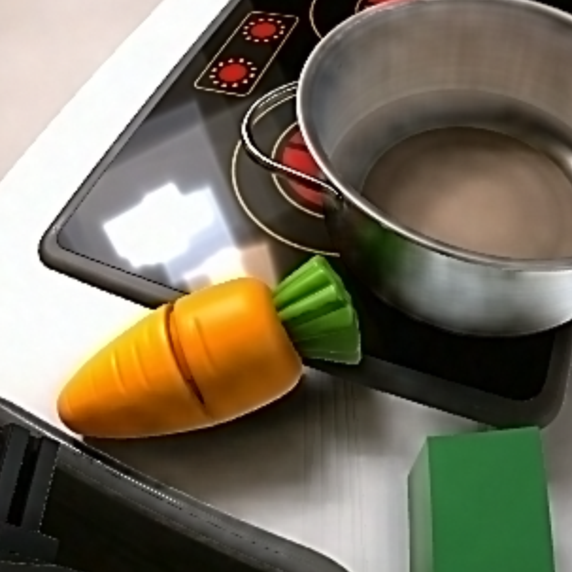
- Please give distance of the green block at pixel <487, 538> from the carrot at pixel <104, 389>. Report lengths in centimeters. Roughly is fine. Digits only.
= 10
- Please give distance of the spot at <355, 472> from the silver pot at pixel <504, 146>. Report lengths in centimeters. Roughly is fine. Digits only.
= 14
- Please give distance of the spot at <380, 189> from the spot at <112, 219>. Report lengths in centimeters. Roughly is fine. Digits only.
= 10
